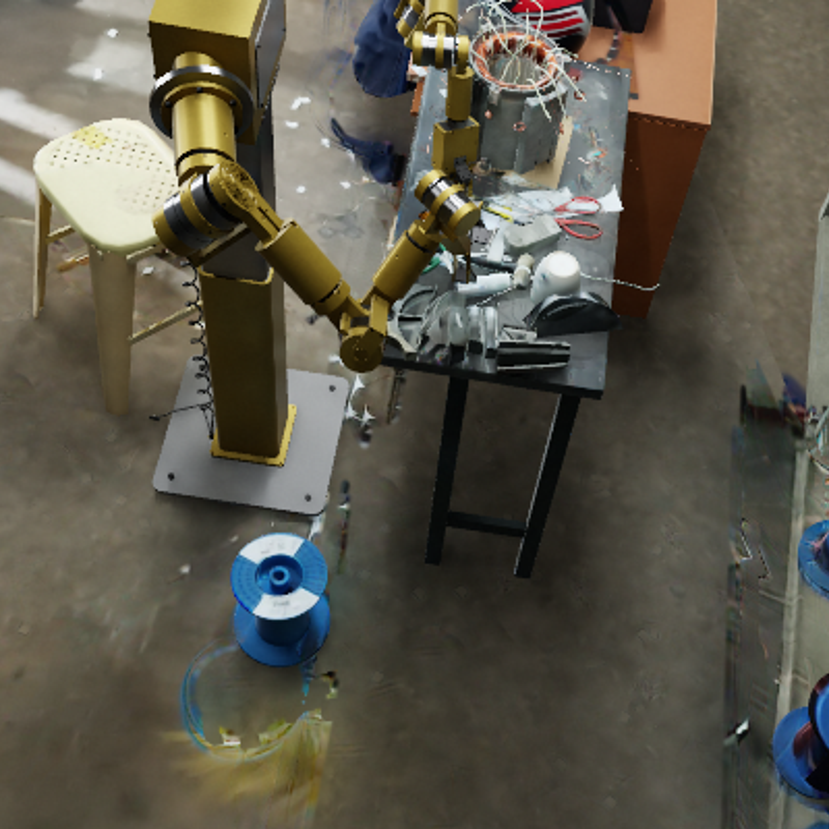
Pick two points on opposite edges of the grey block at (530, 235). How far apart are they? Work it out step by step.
Real size ≈ 12.9 cm
Edge pixels: (504, 244), (559, 226)
Size in the image = √((559 - 504)² + (244 - 226)²) = 58 px
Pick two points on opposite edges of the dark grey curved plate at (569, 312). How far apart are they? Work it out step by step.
Real size ≈ 17.8 cm
Edge pixels: (524, 317), (611, 309)
Size in the image = √((611 - 524)² + (317 - 309)²) = 87 px
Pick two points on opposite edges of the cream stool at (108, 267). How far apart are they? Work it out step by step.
Real size ≈ 67.1 cm
Edge pixels: (87, 126), (128, 391)
Size in the image = √((128 - 87)² + (391 - 126)²) = 268 px
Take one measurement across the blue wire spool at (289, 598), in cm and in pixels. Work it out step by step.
Real size ≈ 19.2 cm
Edge pixels: (238, 602), (323, 597)
Size in the image = √((323 - 238)² + (602 - 597)²) = 85 px
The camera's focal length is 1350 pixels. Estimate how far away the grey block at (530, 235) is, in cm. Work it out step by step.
Depth = focal length × real size / size in the image = 1350 × 12.9 / 58 = 300.3 cm
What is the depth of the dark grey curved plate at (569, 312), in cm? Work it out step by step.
Depth = focal length × real size / size in the image = 1350 × 17.8 / 87 = 276.2 cm
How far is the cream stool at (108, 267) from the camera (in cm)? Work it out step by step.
Depth = focal length × real size / size in the image = 1350 × 67.1 / 268 = 338.0 cm
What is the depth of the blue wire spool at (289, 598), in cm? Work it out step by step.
Depth = focal length × real size / size in the image = 1350 × 19.2 / 85 = 304.9 cm
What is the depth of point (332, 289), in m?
2.28
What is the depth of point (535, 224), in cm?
289.1
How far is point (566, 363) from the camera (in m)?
2.74
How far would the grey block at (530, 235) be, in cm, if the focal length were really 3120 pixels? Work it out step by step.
Depth = focal length × real size / size in the image = 3120 × 12.9 / 58 = 693.9 cm
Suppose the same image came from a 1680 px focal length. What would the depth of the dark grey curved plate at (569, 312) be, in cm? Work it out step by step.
Depth = focal length × real size / size in the image = 1680 × 17.8 / 87 = 343.7 cm
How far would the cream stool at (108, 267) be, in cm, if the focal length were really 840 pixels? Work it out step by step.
Depth = focal length × real size / size in the image = 840 × 67.1 / 268 = 210.3 cm
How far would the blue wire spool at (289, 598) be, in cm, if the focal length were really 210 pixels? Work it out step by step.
Depth = focal length × real size / size in the image = 210 × 19.2 / 85 = 47.4 cm
